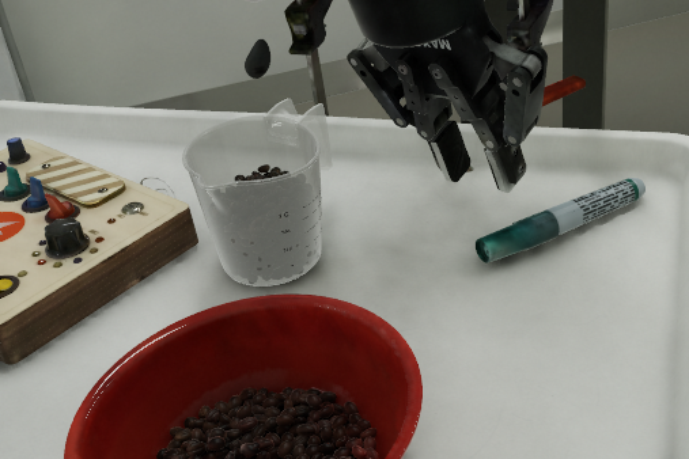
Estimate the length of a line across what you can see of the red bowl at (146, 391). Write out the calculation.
Actual size ≈ 15.7 cm
Edges: (102, 376), (420, 376)
Apparent size = 420 - 102 = 318 px
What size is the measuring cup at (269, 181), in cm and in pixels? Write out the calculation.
Actual size ≈ 11.0 cm
Edges: (246, 116), (303, 274)
Apparent size = √((303 - 246)² + (274 - 116)²) = 168 px
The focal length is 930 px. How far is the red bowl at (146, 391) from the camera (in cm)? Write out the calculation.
Distance from the camera = focal length · actual size / apparent size = 930 · 15.7 / 318 = 45.9 cm
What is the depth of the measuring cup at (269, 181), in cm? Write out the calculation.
Distance from the camera = focal length · actual size / apparent size = 930 · 11.0 / 168 = 60.9 cm
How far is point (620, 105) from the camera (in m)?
2.354
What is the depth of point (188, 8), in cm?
225.4
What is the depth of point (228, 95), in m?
2.400
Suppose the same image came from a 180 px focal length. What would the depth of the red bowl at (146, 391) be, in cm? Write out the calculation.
Distance from the camera = focal length · actual size / apparent size = 180 · 15.7 / 318 = 8.9 cm
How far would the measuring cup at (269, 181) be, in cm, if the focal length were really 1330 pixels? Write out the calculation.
Distance from the camera = focal length · actual size / apparent size = 1330 · 11.0 / 168 = 87.1 cm
